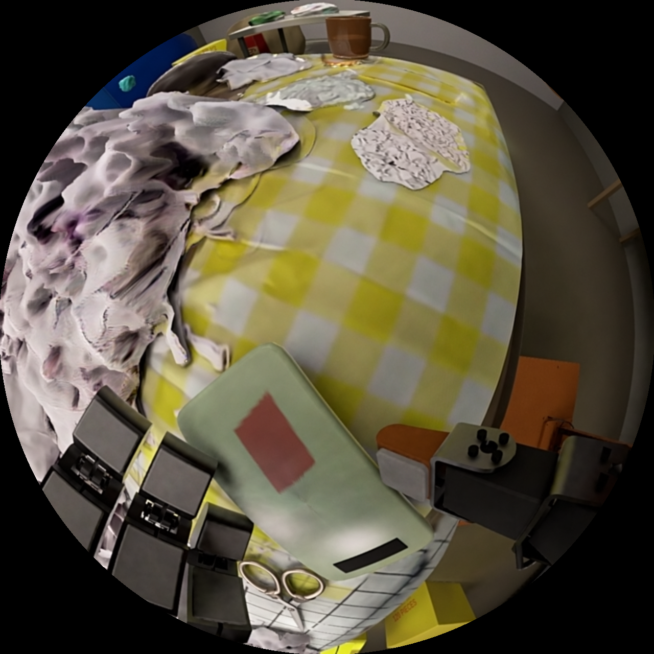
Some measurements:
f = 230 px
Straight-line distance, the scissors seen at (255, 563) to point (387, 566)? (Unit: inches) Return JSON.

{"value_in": 4.4}

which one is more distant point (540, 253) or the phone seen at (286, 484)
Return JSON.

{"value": "point (540, 253)"}

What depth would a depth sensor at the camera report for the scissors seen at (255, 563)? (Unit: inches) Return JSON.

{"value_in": 4.3}

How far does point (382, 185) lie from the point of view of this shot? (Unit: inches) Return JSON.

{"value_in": 5.8}

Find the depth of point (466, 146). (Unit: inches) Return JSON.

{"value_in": 5.7}

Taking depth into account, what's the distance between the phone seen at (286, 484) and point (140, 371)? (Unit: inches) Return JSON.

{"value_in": 6.3}

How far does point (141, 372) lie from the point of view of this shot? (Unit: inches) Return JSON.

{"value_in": 5.8}

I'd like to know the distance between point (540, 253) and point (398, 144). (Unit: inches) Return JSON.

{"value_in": 53.3}

